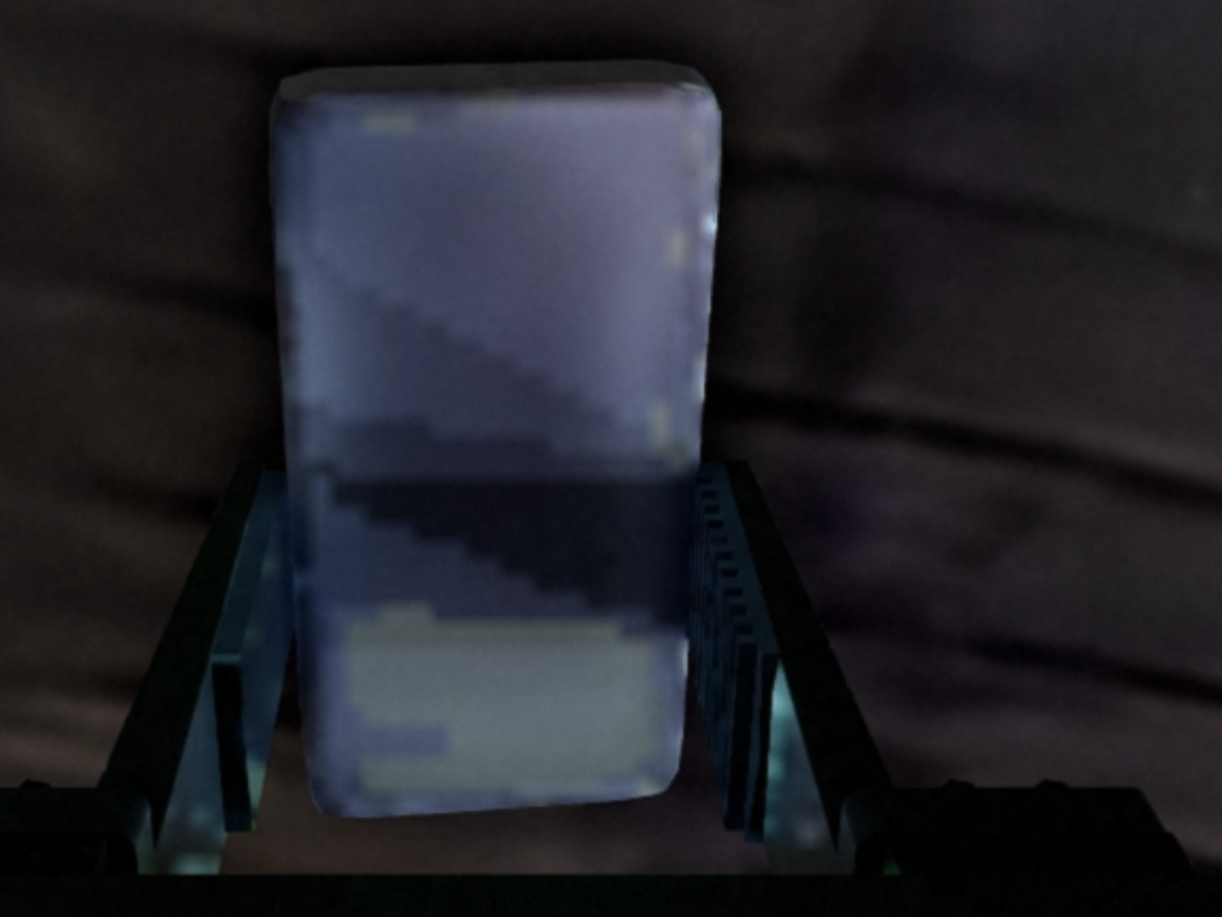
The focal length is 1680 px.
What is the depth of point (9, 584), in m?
0.235
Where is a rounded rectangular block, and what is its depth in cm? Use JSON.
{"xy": [484, 260], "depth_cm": 19.5}
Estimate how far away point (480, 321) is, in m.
0.199
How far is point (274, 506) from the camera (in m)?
0.206
